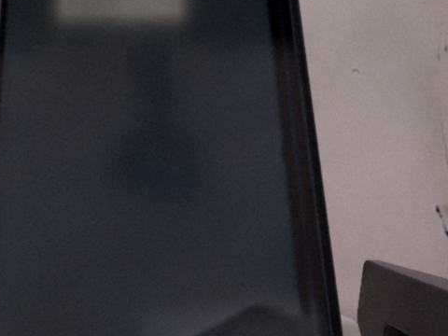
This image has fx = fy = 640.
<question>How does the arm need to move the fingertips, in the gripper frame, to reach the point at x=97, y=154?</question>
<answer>That's 1.1 cm to the left, 1.8 cm up and 3.4 cm forward.</answer>
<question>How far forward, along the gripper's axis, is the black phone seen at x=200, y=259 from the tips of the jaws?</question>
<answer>That'd be 1.6 cm.</answer>
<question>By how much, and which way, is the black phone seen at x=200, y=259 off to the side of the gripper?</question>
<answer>About 1.3 cm to the right, I think.</answer>
